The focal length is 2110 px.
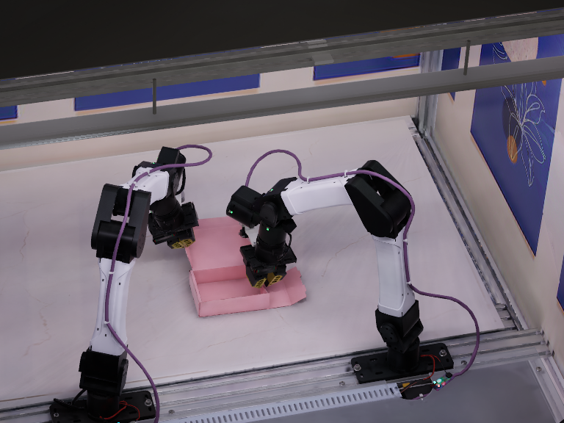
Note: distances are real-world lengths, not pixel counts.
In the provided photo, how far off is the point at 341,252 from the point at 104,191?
73.2 centimetres

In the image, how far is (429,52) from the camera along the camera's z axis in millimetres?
4744

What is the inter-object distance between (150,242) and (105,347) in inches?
20.99

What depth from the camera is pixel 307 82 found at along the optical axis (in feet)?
15.59

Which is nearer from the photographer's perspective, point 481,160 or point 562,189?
point 562,189

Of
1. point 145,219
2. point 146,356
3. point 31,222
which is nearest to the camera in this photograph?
point 145,219

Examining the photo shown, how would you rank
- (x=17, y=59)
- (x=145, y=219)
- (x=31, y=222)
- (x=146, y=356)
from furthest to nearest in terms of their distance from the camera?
1. (x=31, y=222)
2. (x=146, y=356)
3. (x=145, y=219)
4. (x=17, y=59)

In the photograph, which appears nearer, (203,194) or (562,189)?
(562,189)

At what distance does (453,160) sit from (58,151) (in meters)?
0.89

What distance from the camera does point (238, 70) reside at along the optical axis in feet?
11.02

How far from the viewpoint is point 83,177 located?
15.311 ft

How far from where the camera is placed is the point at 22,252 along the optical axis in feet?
14.67

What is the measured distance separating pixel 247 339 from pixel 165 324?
0.565 feet

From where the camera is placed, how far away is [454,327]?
171.06 inches

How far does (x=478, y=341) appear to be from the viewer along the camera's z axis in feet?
13.89

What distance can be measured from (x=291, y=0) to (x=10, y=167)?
1.39m

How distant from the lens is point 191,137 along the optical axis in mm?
4768

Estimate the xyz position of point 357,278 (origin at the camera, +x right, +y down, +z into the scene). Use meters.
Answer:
(0.159, 0.142, 4.447)

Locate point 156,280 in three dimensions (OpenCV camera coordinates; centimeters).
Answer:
(-26.3, 14.6, 441.9)

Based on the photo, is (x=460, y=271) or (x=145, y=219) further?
(x=460, y=271)

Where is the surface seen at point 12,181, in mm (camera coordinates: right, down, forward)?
(-594, -67, 4648)

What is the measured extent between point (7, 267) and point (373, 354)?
799 mm

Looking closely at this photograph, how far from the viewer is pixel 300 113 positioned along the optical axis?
15.768 ft
